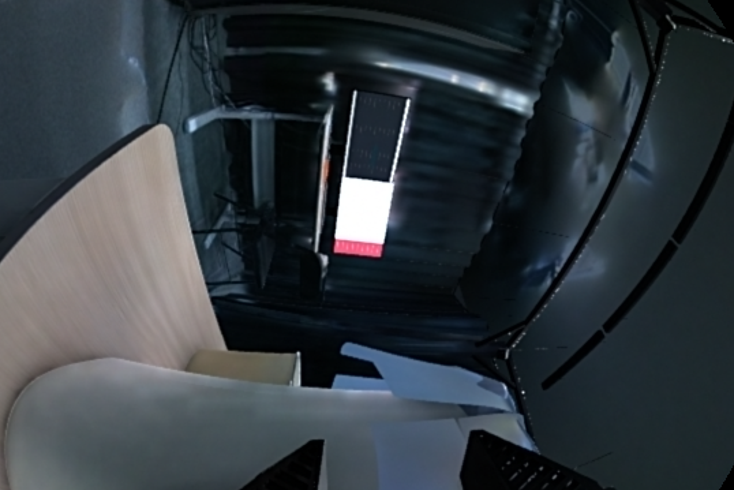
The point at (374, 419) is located 4 cm from the end effector's fingertips.
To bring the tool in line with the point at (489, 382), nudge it right.
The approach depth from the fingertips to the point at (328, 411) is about 4 cm.
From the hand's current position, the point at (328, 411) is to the left.
